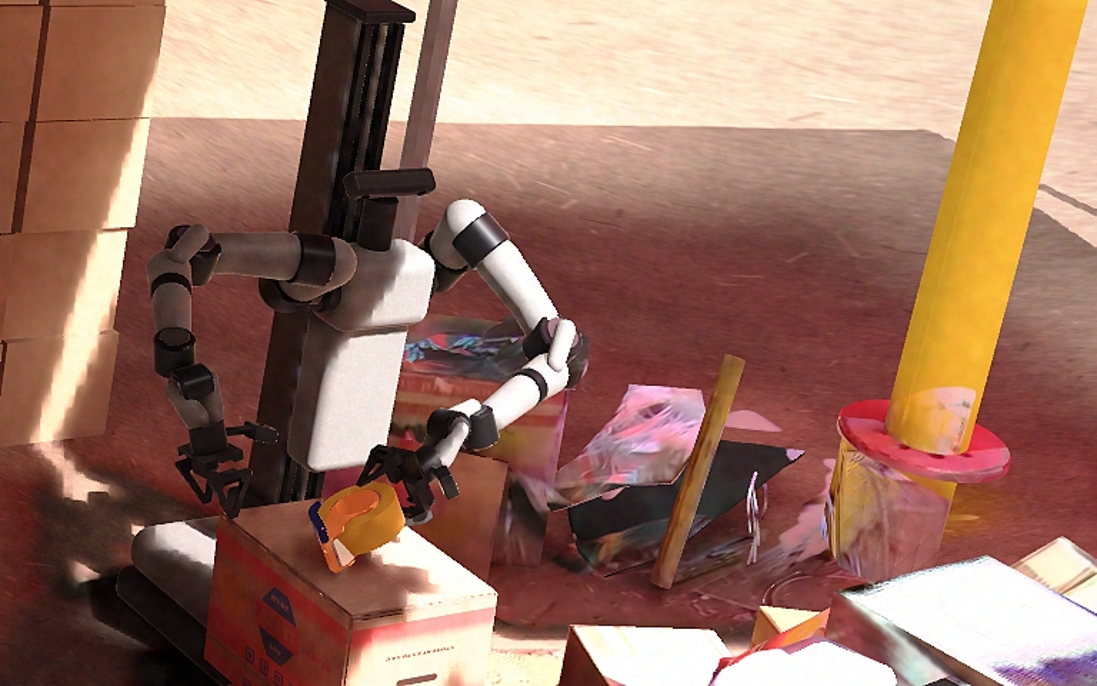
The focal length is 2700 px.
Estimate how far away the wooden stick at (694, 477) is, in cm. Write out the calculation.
Real size ≈ 49.8 cm
Endpoints: (659, 585), (735, 356)
Size in the image = sqrt((735 - 659)^2 + (585 - 356)^2) = 241 px
Depth = focal length * real size / size in the image = 2700 * 49.8 / 241 = 557.9 cm
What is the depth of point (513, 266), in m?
4.669
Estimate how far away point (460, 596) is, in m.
4.244
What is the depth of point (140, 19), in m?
5.391
